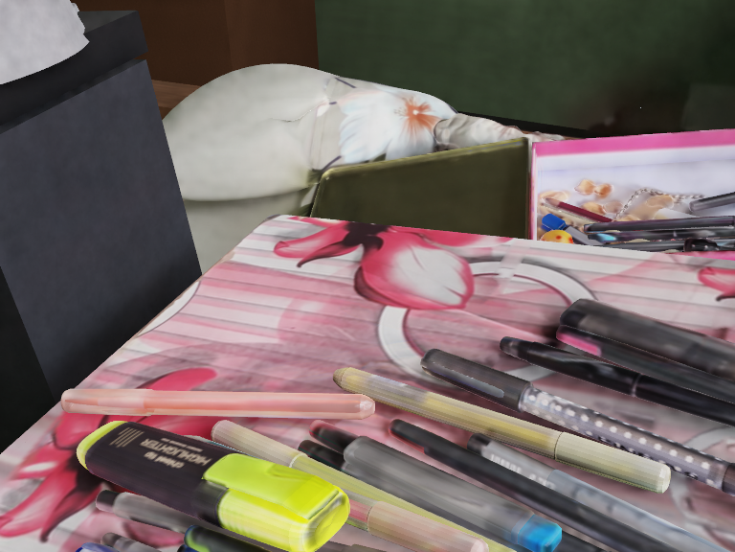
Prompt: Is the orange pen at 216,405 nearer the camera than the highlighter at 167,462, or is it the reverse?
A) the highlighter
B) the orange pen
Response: A) the highlighter

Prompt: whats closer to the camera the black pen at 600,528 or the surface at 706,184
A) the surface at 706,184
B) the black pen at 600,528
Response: B) the black pen at 600,528

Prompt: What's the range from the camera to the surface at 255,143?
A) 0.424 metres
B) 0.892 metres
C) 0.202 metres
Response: B) 0.892 metres

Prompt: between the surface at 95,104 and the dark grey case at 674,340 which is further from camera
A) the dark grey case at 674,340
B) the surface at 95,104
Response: B) the surface at 95,104

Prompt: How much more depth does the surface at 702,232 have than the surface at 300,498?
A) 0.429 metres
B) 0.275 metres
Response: A) 0.429 metres

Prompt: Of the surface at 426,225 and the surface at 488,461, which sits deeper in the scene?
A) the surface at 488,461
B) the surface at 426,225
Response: B) the surface at 426,225

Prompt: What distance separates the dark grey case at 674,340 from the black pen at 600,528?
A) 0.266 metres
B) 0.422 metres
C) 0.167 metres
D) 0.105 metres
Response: D) 0.105 metres

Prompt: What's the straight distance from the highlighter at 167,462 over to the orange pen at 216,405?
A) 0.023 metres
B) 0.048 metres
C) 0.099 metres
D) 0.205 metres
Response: B) 0.048 metres

